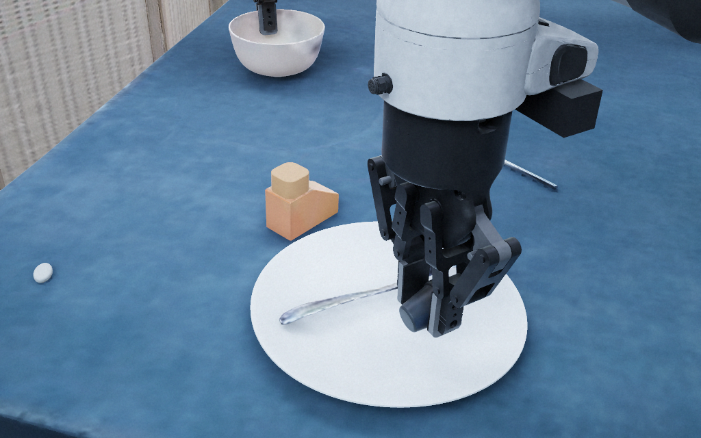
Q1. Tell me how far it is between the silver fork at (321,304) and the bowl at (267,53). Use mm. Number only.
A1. 410

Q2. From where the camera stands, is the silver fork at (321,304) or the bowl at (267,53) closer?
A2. silver fork

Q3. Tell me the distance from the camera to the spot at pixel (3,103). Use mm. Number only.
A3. 1587

